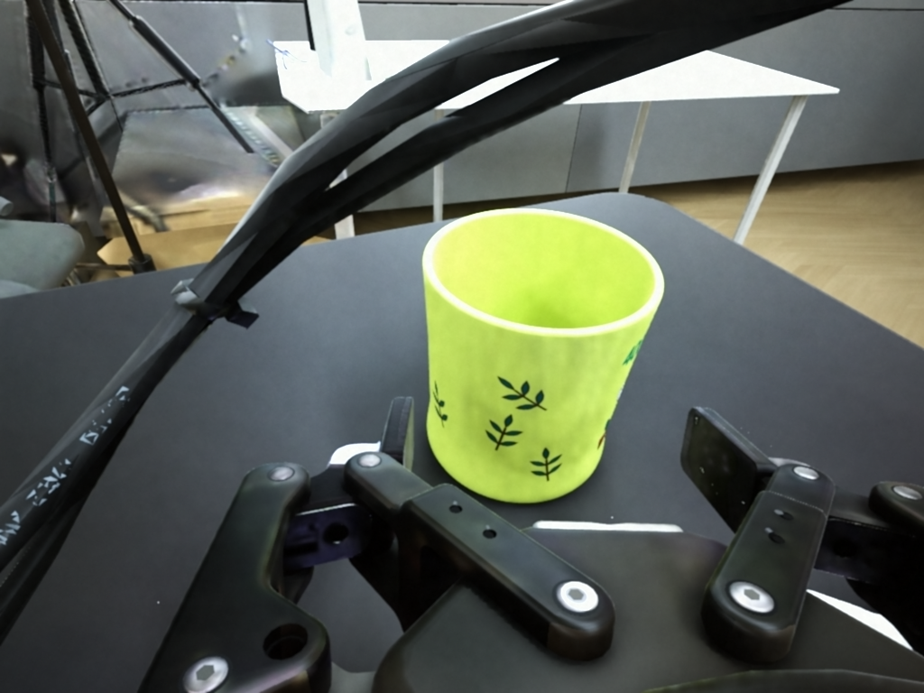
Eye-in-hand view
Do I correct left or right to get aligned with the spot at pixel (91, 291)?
left
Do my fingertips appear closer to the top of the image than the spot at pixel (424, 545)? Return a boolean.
true
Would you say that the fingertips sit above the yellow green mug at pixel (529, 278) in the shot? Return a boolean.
false
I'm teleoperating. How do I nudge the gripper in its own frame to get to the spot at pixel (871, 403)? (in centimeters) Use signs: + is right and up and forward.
[19.2, -3.6, 9.0]
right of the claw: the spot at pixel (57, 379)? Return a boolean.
false
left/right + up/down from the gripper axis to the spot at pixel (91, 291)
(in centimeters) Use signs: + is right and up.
[-26.2, 1.2]
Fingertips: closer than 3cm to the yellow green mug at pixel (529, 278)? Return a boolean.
false
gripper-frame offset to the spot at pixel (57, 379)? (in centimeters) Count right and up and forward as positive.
[-23.6, -1.9, 8.2]
